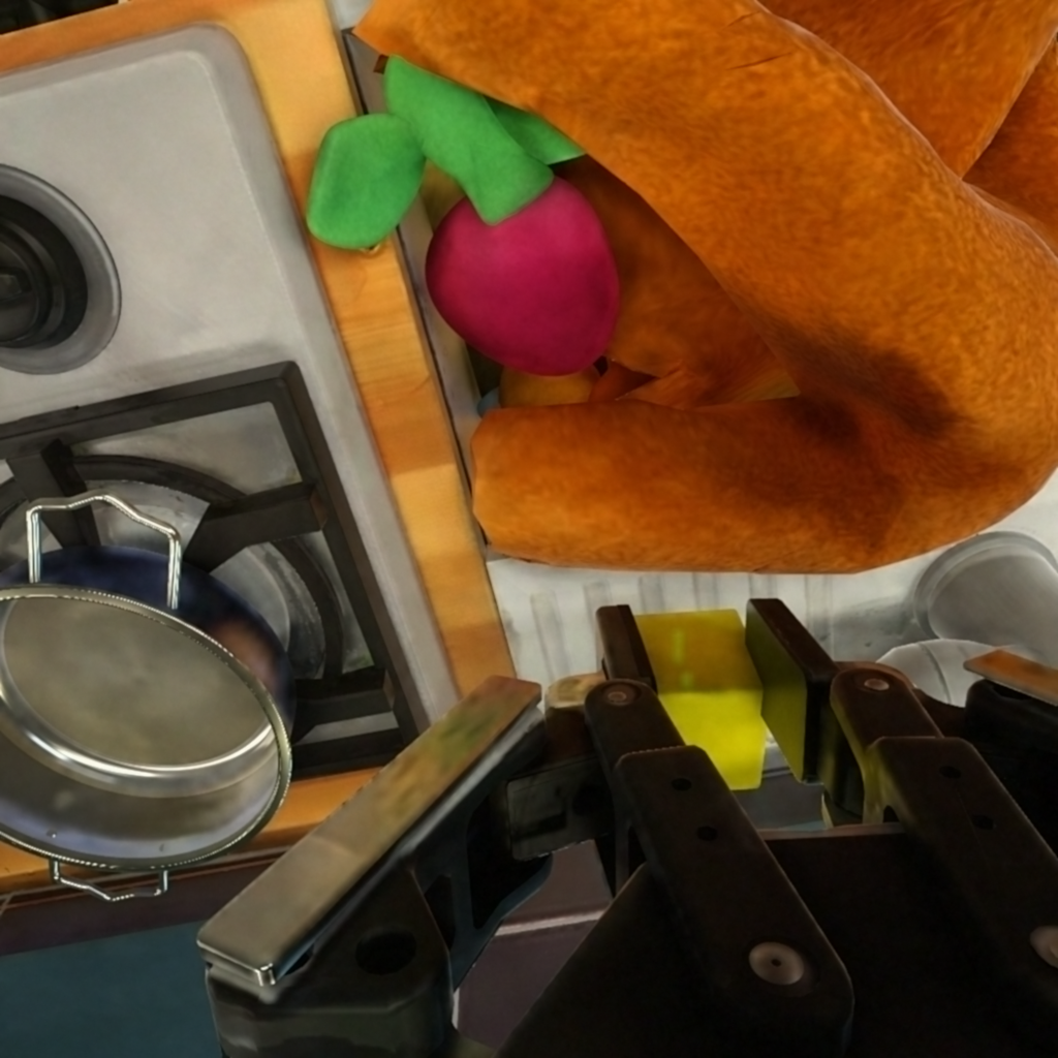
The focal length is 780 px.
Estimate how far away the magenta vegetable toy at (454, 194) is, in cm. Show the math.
Real size ~ 8.8 cm
Endpoints: (347, 119), (617, 310)
Apparent size = sqrt((617 - 347)**2 + (310 - 119)**2) = 331 px
Depth = focal length * real size / apparent size = 780 * 8.8 / 331 = 20.7 cm
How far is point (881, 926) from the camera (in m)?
0.080
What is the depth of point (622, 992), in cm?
7.4
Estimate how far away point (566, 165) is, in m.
0.219
